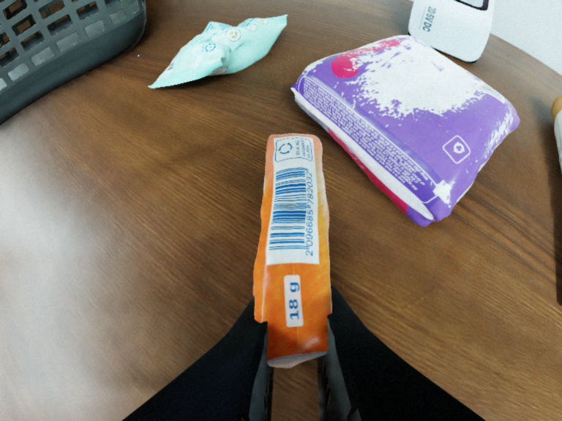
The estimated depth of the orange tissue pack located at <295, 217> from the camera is 79 mm.
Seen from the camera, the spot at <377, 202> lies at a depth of 150 mm.
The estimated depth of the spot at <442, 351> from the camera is 106 mm.
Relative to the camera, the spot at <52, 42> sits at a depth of 194 mm.
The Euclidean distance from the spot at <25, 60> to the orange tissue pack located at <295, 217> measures 345 mm.
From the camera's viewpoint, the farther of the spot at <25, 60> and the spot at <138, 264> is the spot at <25, 60>.
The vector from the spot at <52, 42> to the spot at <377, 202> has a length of 345 mm.
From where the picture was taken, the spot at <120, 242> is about 143 mm away.
